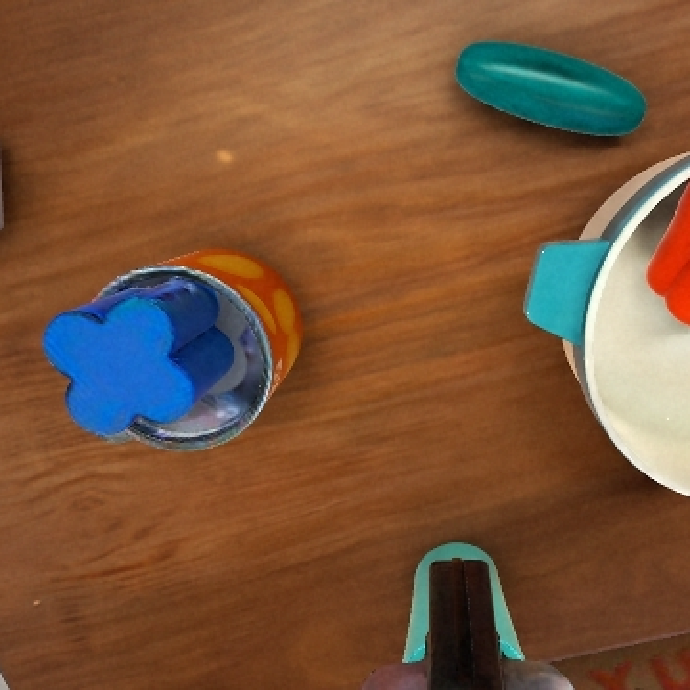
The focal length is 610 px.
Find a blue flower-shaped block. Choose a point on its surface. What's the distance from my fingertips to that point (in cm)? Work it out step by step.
Where the fingertips would meet: pixel (456, 597), depth ≈ 13.4 cm
Blue flower-shaped block: pixel (138, 355), depth ≈ 17.0 cm
Forward = object depth - fingertip depth = 17.0 - 13.4 = 3.6 cm
Right of the fingertips ≈ -8.6 cm
Down from the fingertips ≈ -5.2 cm
Distance = sqrt(forward^2 + right^2 + down^2) = sqrt(3.6^2 + (-8.6)^2 + (-5.2)^2) = 10.7 cm
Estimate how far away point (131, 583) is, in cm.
28.9
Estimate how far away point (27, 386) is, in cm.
26.3
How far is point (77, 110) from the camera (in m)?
0.235
